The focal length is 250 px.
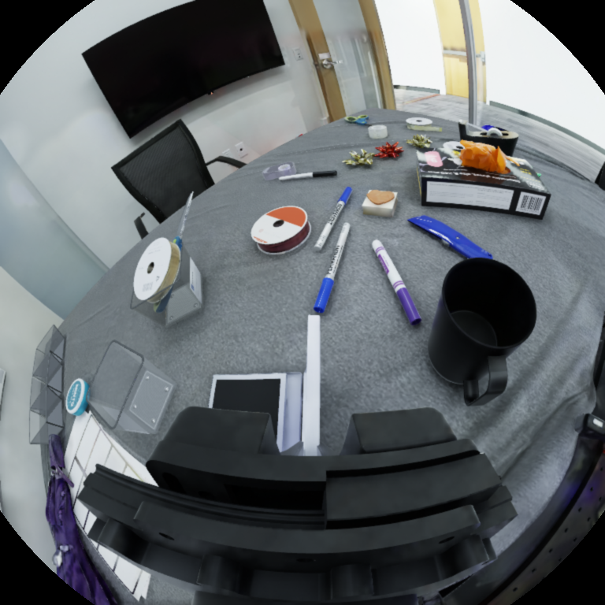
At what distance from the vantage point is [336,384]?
10.21 inches

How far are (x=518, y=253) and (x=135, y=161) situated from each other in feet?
4.94

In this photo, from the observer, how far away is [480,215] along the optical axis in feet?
1.09

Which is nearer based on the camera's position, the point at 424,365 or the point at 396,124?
the point at 424,365

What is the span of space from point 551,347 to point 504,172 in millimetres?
305

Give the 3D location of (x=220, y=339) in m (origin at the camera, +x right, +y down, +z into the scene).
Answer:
(-0.112, 0.052, 0.334)

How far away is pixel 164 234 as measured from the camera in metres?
0.59

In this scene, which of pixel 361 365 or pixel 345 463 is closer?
pixel 345 463

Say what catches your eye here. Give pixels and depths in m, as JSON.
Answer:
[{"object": "purple umbrella", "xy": [55, 440], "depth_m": 0.278}, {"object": "ribbon spool", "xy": [150, 266], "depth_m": 0.341}, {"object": "clear box", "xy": [120, 393], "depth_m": 0.294}, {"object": "orange glove", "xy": [473, 156], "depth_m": 0.274}, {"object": "black cup", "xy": [495, 317], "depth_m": 0.199}]

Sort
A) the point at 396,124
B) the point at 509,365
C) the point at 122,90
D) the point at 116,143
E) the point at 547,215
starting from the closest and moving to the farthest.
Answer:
the point at 509,365 < the point at 547,215 < the point at 396,124 < the point at 122,90 < the point at 116,143

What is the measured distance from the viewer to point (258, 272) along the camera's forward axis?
1.273ft

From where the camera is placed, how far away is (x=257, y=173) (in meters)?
0.62

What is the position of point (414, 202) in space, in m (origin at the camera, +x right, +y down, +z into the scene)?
(0.196, -0.176, 0.389)

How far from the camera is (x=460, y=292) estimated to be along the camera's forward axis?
20.8 centimetres

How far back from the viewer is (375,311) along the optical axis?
29.6cm

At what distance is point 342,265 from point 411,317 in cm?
12.9

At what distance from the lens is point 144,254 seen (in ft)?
1.15

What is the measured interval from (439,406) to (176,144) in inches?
58.13
